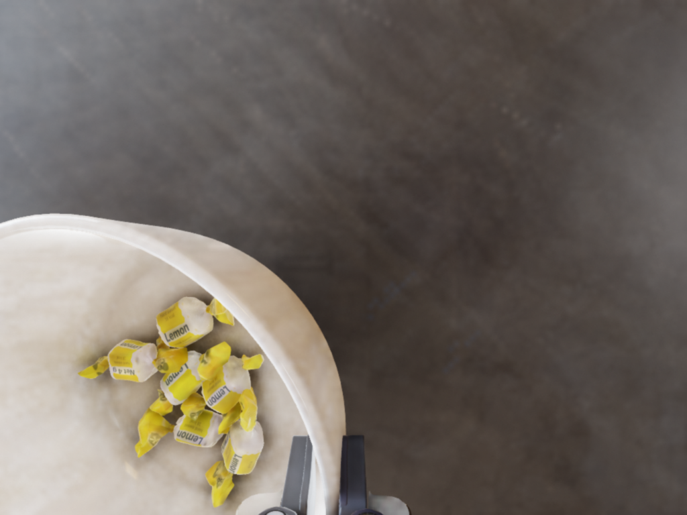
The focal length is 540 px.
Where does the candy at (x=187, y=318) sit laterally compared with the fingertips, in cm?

Roughly 5.7 centimeters left for the candy at (x=187, y=318).

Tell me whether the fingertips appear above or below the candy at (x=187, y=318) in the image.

In the image, the fingertips are below the candy at (x=187, y=318).

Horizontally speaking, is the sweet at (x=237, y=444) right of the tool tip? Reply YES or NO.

NO

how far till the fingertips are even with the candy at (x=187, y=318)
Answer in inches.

1.8 inches along the approach axis.

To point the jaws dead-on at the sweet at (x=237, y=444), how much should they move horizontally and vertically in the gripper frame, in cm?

Move 3.7 centimeters left and 1.6 centimeters down.

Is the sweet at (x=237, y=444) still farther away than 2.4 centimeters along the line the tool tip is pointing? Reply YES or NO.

YES

